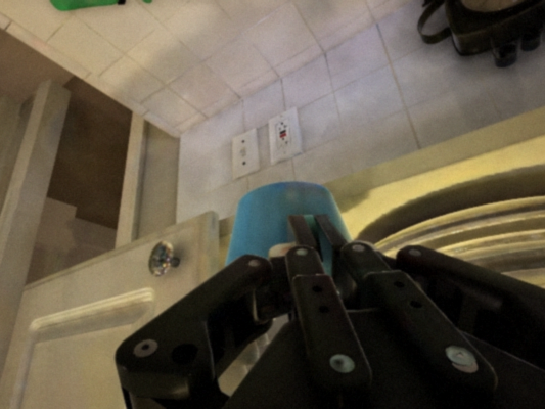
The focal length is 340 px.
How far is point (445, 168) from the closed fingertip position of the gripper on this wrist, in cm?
12.7

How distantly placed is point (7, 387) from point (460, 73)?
782mm

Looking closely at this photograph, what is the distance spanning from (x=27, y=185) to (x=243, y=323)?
6.041 ft

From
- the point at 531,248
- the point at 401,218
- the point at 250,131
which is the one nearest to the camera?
the point at 531,248

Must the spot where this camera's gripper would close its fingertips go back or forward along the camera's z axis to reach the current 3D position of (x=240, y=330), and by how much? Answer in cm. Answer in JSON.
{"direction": "back", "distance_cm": 5.4}

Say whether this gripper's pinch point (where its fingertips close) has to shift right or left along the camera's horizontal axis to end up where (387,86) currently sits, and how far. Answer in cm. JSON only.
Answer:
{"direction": "right", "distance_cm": 18.9}

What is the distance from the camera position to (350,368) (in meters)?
0.069

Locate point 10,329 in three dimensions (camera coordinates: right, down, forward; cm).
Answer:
(-107.4, 51.4, 132.3)

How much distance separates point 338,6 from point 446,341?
703 mm

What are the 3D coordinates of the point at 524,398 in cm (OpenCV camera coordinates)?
(5.1, 3.9, 7.1)

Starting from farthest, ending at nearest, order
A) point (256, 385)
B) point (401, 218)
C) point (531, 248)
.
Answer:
point (401, 218), point (531, 248), point (256, 385)

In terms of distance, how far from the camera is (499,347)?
108 mm

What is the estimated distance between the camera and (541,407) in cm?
6.9

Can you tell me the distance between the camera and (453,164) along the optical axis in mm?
234

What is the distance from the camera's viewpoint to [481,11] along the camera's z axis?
1.705ft

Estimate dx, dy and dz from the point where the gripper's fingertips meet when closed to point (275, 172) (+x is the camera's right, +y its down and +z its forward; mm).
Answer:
(-12, -81, 523)

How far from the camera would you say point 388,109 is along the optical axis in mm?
604

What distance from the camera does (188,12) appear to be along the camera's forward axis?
2.040 feet

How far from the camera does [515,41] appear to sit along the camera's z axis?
52.5 centimetres

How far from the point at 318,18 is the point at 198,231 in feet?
1.812

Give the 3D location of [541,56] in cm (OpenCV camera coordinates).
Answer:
(38.0, -20.9, 49.8)

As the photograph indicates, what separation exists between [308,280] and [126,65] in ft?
2.505

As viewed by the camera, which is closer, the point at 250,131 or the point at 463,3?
the point at 463,3

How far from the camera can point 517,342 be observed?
0.097 m

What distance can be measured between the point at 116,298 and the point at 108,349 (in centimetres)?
4.9

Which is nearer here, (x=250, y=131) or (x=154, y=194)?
(x=250, y=131)
